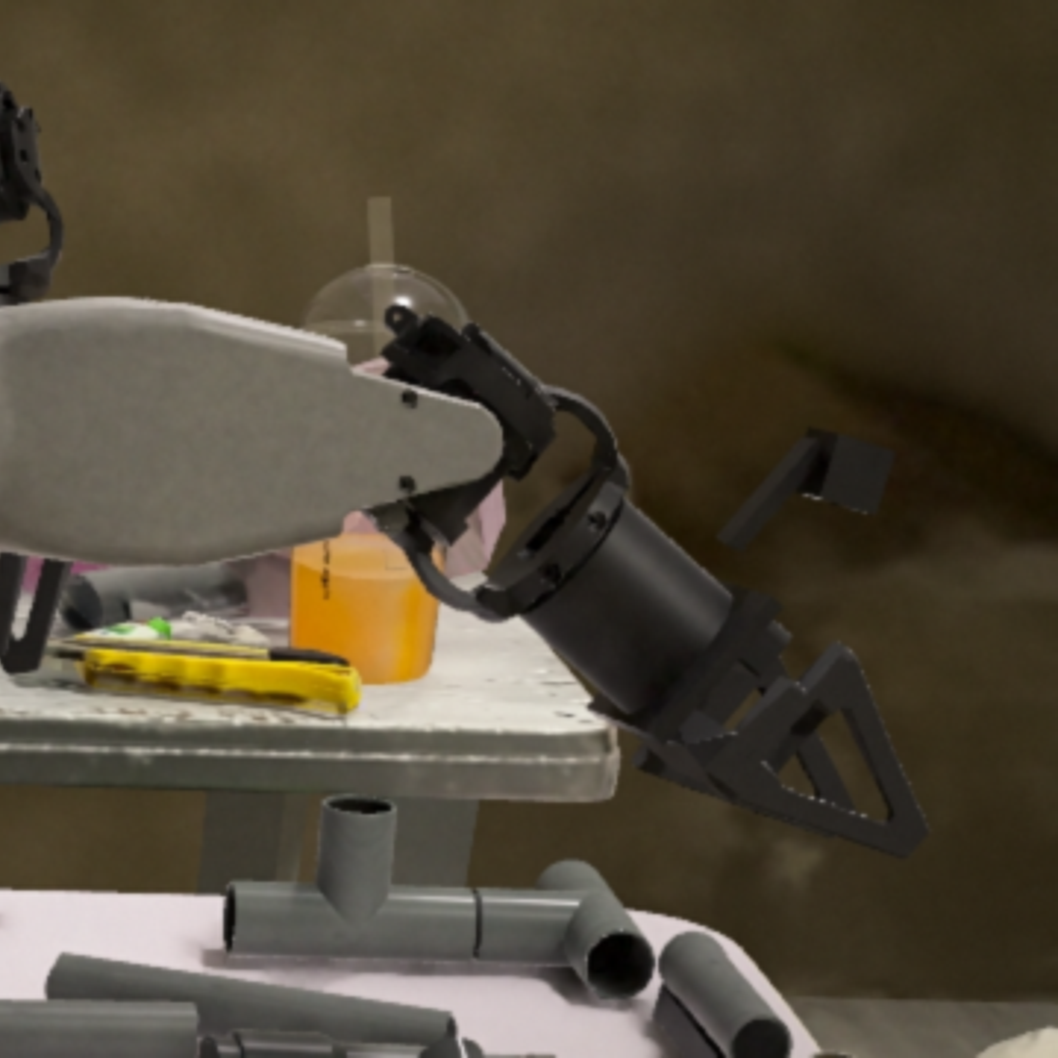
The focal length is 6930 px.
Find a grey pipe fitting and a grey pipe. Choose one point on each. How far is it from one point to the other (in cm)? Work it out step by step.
Grey pipe fitting: at (365, 930), depth: about 288.3 cm
Grey pipe: at (695, 953), depth: about 282.0 cm
Difference across the image: about 13.2 cm
Depth difference = 288.3 - 282.0 = 6.3 cm
Total distance = sqrt(difference across the image^2 + depth difference^2) = sqrt(13.2^2 + 6.3^2) = 14.6 cm
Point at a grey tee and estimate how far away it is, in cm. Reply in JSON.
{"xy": [574, 921], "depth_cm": 289.1}
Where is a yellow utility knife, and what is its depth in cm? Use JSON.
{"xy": [198, 671], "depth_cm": 316.3}
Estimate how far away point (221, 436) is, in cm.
240.9
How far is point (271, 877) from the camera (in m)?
3.574
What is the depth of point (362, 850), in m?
2.875
